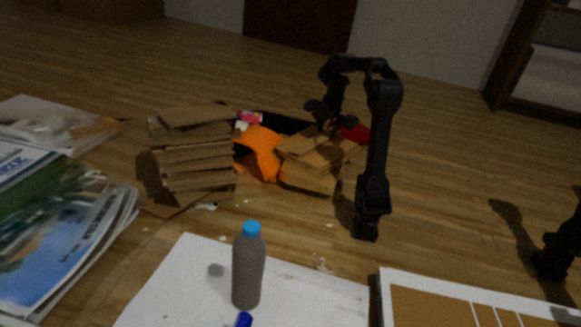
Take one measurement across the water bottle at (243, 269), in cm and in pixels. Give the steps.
Real span ≈ 6.1 cm
Opposite edges: (231, 269), (264, 269)
Span in the image = 264 − 231 = 33 px
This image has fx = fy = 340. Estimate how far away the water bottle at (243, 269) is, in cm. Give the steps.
Distance = focal length × real span ÷ span in the image = 340 × 6.1 ÷ 33 = 62.8 cm
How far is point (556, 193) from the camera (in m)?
1.287
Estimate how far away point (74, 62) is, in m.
1.705
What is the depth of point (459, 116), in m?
1.822
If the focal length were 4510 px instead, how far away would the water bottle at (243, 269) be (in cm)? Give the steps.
Distance = focal length × real span ÷ span in the image = 4510 × 6.1 ÷ 33 = 833.7 cm
